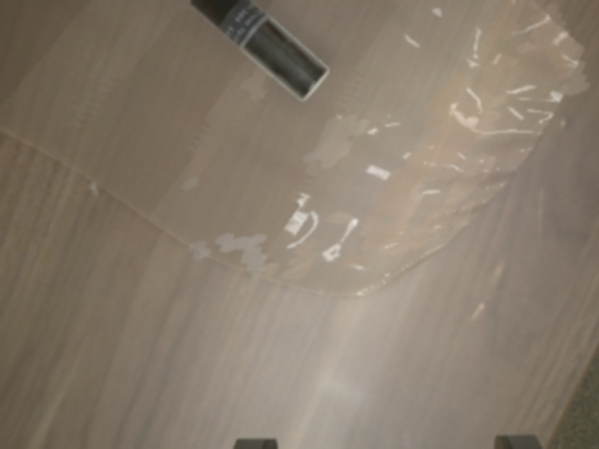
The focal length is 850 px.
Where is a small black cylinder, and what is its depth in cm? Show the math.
Pixel: (286, 56)
Edge pixels: (245, 54), (274, 20)
Size in pixels = sqrt((274 - 245)^2 + (54 - 20)^2) = 45 px
Physical size ≈ 1.9 cm
Distance from the camera = focal length * physical size / size in pixels = 850 * 1.9 / 45 = 35.9 cm
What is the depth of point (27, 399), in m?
0.385
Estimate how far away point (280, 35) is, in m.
0.350
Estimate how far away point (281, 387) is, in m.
0.387
